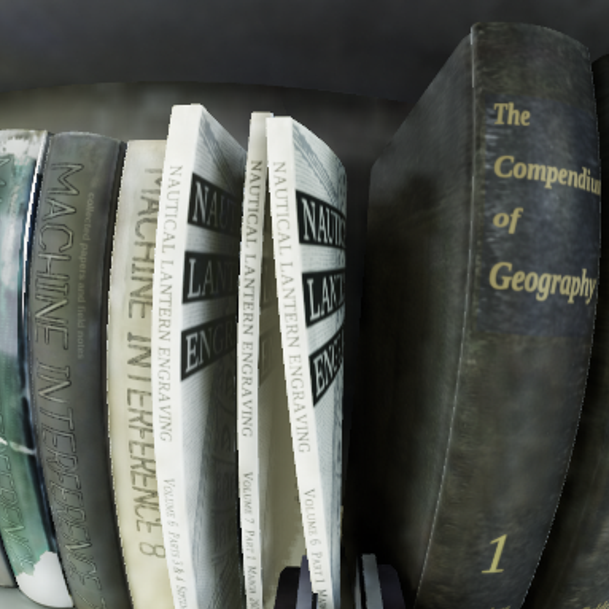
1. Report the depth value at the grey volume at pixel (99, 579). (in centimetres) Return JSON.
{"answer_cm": 14.7}
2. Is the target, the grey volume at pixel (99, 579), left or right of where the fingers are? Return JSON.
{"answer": "left"}
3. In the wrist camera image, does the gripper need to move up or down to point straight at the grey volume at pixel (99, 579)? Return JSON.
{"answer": "down"}
